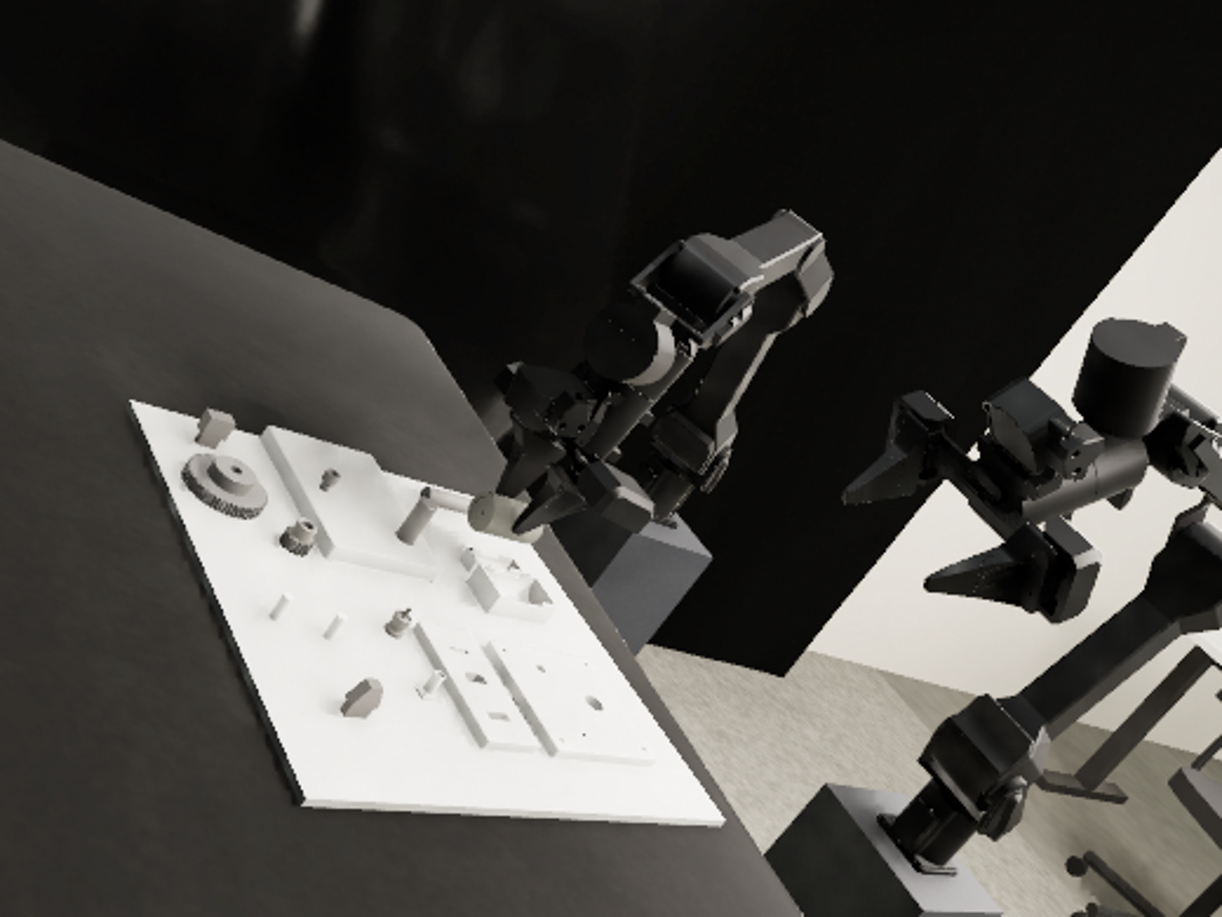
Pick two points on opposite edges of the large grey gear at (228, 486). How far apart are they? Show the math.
Real size ~ 6.2 cm
Endpoints: (188, 459), (262, 509)
Apparent size = sqrt((262 - 188)**2 + (509 - 459)**2) = 89 px
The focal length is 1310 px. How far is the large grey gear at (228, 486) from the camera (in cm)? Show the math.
Depth = focal length * real size / apparent size = 1310 * 6.2 / 89 = 91.3 cm
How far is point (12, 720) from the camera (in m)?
0.635
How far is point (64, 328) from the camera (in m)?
1.008
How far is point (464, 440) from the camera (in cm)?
133.3
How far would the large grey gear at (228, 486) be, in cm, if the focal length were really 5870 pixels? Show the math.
Depth = focal length * real size / apparent size = 5870 * 6.2 / 89 = 408.9 cm
